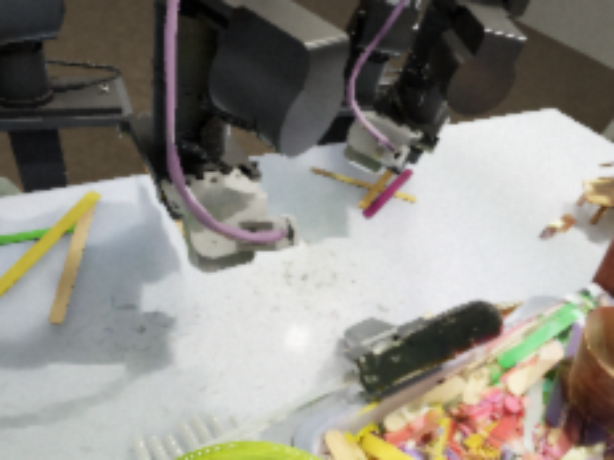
Input: Could you estimate how far the black hot glue gun at (416,345) is from the camera?
Output: Approximately 27.4 cm.
Input: Could you estimate how far the point at (374,157) is from the camera?
Output: Approximately 43.8 cm.
Input: Could you estimate how far the point at (308,64) is from the camera?
Output: Approximately 22.8 cm.
Input: Could you estimate how far the point at (239,96) is from the camera?
Output: Approximately 25.3 cm.
Input: Could you estimate how far the point at (514,432) is from the camera?
Output: Approximately 30.8 cm.
Input: Could you estimate how far the point at (236,38) is from the camera?
Output: Approximately 24.9 cm.
